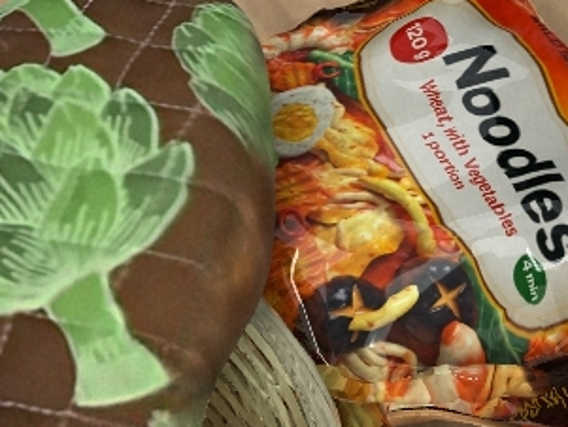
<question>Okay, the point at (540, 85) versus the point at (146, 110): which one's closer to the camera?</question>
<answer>The point at (146, 110).</answer>
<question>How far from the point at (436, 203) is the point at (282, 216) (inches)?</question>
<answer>1.7 inches.</answer>
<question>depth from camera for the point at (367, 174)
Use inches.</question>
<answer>12.9 inches.</answer>
